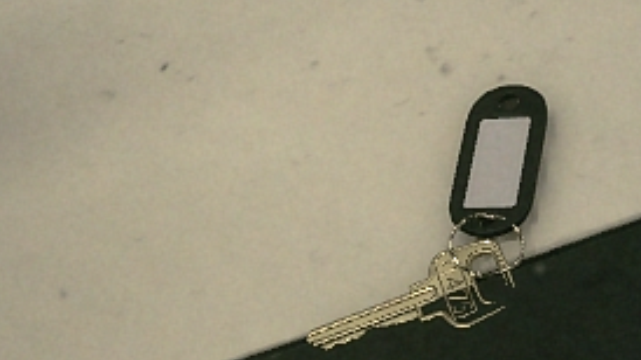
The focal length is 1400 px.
The depth at point (494,94) is 37.1 cm.
The estimated distance from point (202,237) to point (501,323) is 9.4 cm.
Seen from the camera, point (5,220) lies at a depth of 41.0 cm.
From where the picture was taken, point (19,43) is about 46.5 cm away.
Out of point (202,237) and point (501,323), closest to the camera is point (501,323).
In this image, the depth of point (557,190) is roughly 35.0 cm.
From the viewpoint of this photo, point (101,260) is 38.6 cm away.
A string stretched from point (5,220) to point (19,43) would measure 8.0 cm.
